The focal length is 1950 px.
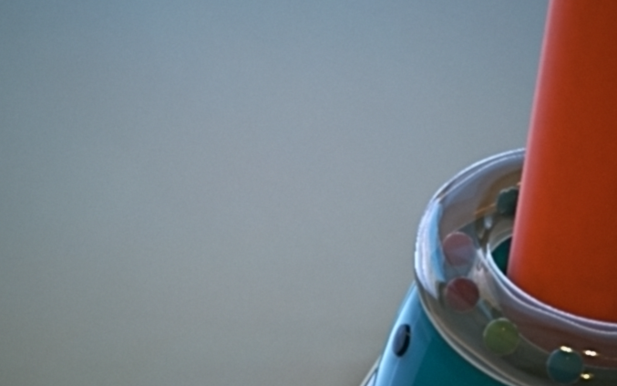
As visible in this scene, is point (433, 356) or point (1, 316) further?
point (1, 316)

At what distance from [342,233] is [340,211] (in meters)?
0.010

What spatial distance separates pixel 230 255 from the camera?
0.523m

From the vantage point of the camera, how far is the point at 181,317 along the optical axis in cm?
50.0

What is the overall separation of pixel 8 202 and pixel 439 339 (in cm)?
16.8

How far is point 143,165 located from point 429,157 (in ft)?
0.274

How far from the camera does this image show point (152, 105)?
22.91 inches

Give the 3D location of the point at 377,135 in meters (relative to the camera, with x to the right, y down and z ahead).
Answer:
(0.020, -0.017, 0.577)

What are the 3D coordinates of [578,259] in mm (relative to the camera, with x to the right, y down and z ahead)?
(55, 14, 397)

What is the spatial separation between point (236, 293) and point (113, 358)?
0.136ft

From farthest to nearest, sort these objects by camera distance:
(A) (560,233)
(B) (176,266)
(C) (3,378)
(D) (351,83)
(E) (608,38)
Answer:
(D) (351,83)
(B) (176,266)
(C) (3,378)
(A) (560,233)
(E) (608,38)

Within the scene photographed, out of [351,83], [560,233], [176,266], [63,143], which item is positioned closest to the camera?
[560,233]

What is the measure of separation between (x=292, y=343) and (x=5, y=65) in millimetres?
155

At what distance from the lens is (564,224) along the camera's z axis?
1.298ft

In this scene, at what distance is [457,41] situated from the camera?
62.5cm

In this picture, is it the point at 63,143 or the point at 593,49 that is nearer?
the point at 593,49

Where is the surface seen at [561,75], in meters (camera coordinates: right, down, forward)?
(0.050, -0.023, 0.382)

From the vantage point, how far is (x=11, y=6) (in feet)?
2.049

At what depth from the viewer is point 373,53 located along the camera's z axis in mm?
616

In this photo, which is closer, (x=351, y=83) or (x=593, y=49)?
(x=593, y=49)

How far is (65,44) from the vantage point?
608mm

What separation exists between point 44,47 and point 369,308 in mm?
157

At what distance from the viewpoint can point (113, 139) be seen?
56.6cm
